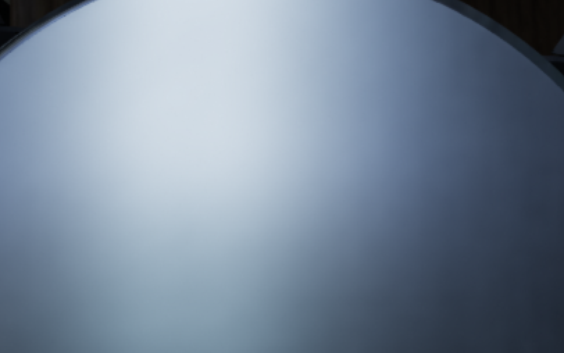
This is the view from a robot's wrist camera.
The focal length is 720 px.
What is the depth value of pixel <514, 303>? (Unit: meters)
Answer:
0.070
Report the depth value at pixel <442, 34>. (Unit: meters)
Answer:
0.070
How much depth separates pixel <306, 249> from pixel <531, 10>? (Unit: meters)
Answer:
0.135
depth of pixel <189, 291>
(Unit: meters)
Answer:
0.069
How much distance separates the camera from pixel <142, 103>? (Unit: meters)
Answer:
0.069
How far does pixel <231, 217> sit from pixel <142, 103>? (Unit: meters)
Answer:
0.014
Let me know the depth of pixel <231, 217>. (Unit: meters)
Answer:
0.069
